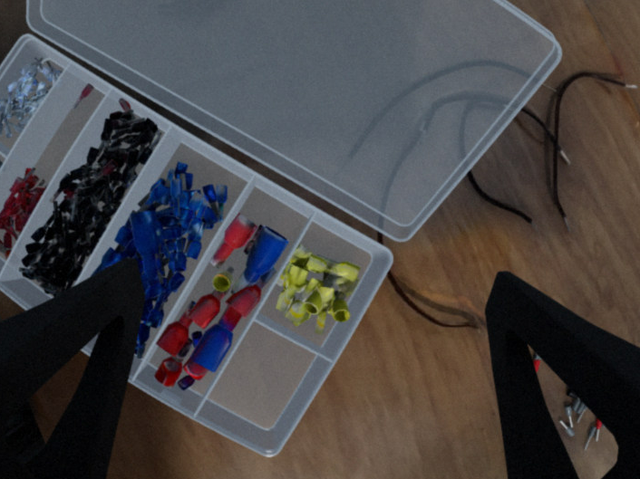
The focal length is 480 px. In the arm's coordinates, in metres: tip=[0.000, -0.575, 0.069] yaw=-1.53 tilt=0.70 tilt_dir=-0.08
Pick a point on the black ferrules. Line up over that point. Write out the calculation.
Black ferrules: pixel (63, 257)
Going straight down, the gripper lands at: (291, 276)
Error right in the picture: about -0.101 m
Error up in the picture: about 0.001 m
Picture right, in the arm's axes = (cos(yaw), sin(yaw)) = (cos(-1.53), sin(-1.53)) = (0.041, -0.999)
Picture up, in the arm's axes = (-sin(yaw), cos(yaw)) = (0.999, 0.041)
Move = error right * picture right + error up * picture up = -0.101 * (0.041, -0.999) + 0.001 * (0.999, 0.041) = (-0.003, 0.101) m
Goal = tip + move = (0.000, -0.575) + (-0.003, 0.101) = (-0.003, -0.474) m
Distance to move = sqrt((-0.003)^2 + 0.101^2) = 0.101 m
Lined up before the move (within 0.02 m)? 0.101 >= 0.02, so no
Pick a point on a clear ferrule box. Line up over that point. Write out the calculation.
Clear ferrule box: pixel (232, 42)
Going straight down, the gripper lands at: (291, 276)
Error right in the picture: about -0.030 m
Error up in the picture: about 0.086 m
Picture right, in the arm's axes = (cos(yaw), sin(yaw)) = (cos(-1.53), sin(-1.53)) = (0.041, -0.999)
Picture up, in the arm's axes = (-sin(yaw), cos(yaw)) = (0.999, 0.041)
Move = error right * picture right + error up * picture up = -0.030 * (0.041, -0.999) + 0.086 * (0.999, 0.041) = (0.085, 0.033) m
Goal = tip + move = (0.000, -0.575) + (0.085, 0.033) = (0.085, -0.542) m
Distance to move = sqrt(0.085^2 + 0.033^2) = 0.091 m
Lined up before the move (within 0.02 m)? 0.091 >= 0.02, so no
